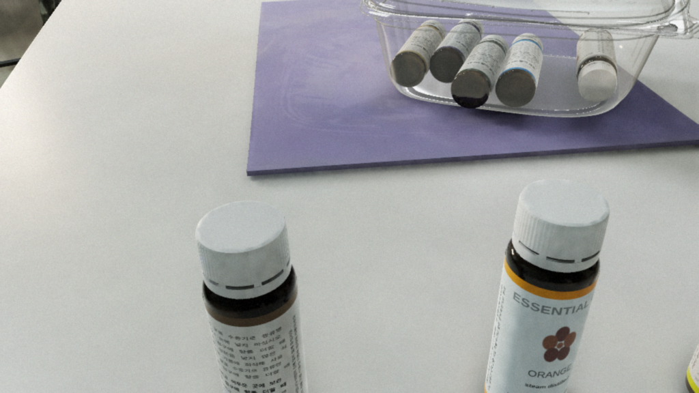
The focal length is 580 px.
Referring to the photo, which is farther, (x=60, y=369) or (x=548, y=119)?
(x=548, y=119)

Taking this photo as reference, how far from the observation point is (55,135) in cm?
34.9

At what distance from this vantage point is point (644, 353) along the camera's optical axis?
20.1 cm

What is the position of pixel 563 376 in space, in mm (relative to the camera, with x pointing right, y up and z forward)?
(60, -50, 162)

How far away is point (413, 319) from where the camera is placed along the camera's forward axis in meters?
0.217

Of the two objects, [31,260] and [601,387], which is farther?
[31,260]

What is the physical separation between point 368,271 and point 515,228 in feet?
0.333

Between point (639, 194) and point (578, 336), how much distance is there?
0.507ft

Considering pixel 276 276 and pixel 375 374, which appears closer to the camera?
pixel 276 276

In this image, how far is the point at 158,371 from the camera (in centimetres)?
19.9

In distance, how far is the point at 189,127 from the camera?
353 mm

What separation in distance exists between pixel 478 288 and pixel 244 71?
0.883 feet

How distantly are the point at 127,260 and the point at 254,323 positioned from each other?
0.434ft

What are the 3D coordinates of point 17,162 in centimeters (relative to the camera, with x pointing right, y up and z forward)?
(-18.4, 1.9, 32.3)

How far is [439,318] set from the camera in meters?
0.217

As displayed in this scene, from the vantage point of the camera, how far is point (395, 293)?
228 millimetres

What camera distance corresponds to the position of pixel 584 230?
0.134m

